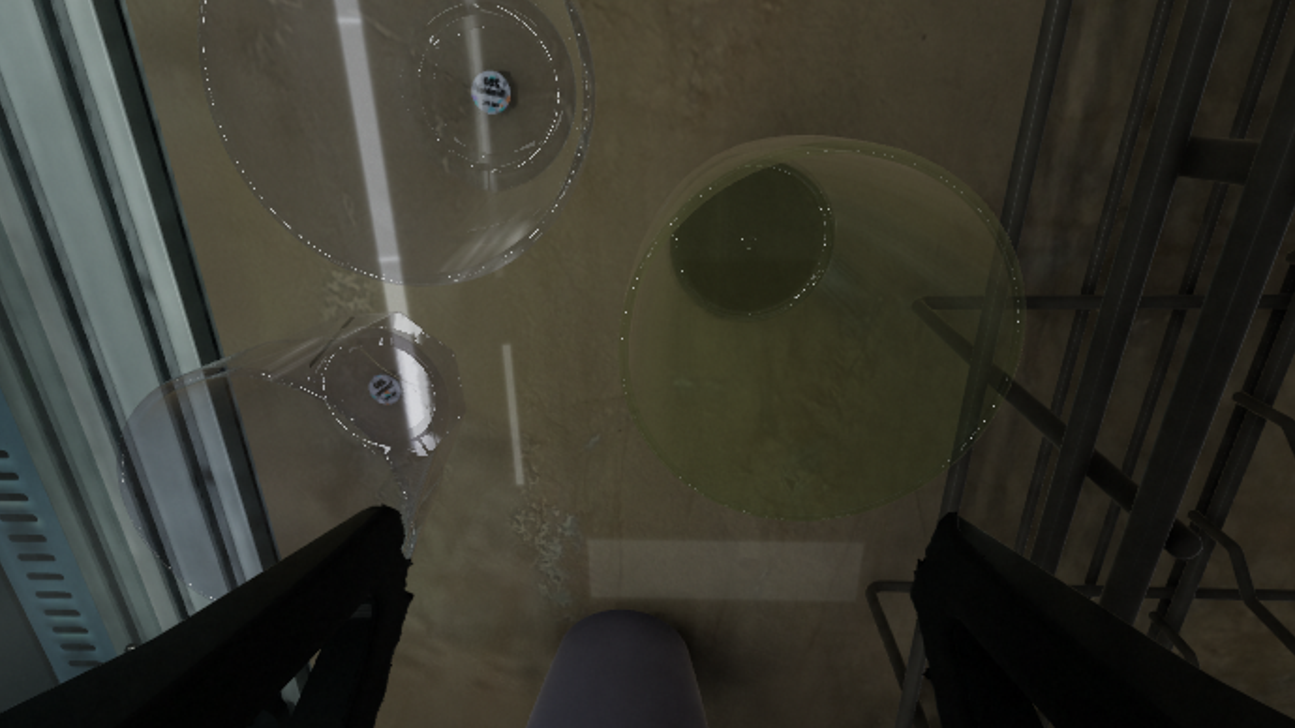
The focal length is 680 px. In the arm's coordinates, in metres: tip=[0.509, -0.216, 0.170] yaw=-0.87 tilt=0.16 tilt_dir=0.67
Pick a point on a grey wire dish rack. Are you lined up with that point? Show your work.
Grey wire dish rack: pixel (1294, 162)
Spot straight below the gripper: (660, 306)
Error right in the picture ≈ 0.070 m
Error up in the picture ≈ 0.050 m
Picture right, in the arm's axes = (cos(yaw), sin(yaw)) = (cos(-0.87), sin(-0.87)) = (0.645, -0.764)
Picture up, in the arm's axes = (-sin(yaw), cos(yaw)) = (0.764, 0.645)
Move = error right * picture right + error up * picture up = 0.070 * (0.645, -0.764) + 0.050 * (0.764, 0.645) = (0.083, -0.021) m
New position = tip + move = (0.509, -0.216) + (0.083, -0.021) = (0.592, -0.237) m
Distance to move = sqrt(0.083^2 + (-0.021)^2) = 0.086 m
Lined up (within 0.02 m)? 0.086 >= 0.02, so no
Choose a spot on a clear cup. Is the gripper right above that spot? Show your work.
Clear cup: pixel (458, 59)
Spot straight below the gripper: (660, 306)
Error right in the picture ≈ -0.063 m
Error up in the picture ≈ 0.069 m
Picture right, in the arm's axes = (cos(yaw), sin(yaw)) = (cos(-0.87), sin(-0.87)) = (0.645, -0.764)
Picture up, in the arm's axes = (-sin(yaw), cos(yaw)) = (0.764, 0.645)
Move = error right * picture right + error up * picture up = -0.063 * (0.645, -0.764) + 0.069 * (0.764, 0.645) = (0.012, 0.093) m
New position = tip + move = (0.509, -0.216) + (0.012, 0.093) = (0.521, -0.123) m
Distance to move = sqrt(0.012^2 + 0.093^2) = 0.094 m
Lined up (within 0.02 m)? 0.094 >= 0.02, so no
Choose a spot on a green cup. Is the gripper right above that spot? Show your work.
Green cup: pixel (858, 261)
Spot straight below the gripper: (660, 306)
Error right in the picture ≈ 0.061 m
Error up in the picture ≈ 0.010 m
Picture right, in the arm's axes = (cos(yaw), sin(yaw)) = (cos(-0.87), sin(-0.87)) = (0.645, -0.764)
Picture up, in the arm's axes = (-sin(yaw), cos(yaw)) = (0.764, 0.645)
Move = error right * picture right + error up * picture up = 0.061 * (0.645, -0.764) + 0.010 * (0.764, 0.645) = (0.047, -0.040) m
New position = tip + move = (0.509, -0.216) + (0.047, -0.040) = (0.556, -0.256) m
Distance to move = sqrt(0.047^2 + (-0.040)^2) = 0.062 m
Lined up (within 0.02 m)? 0.062 >= 0.02, so no
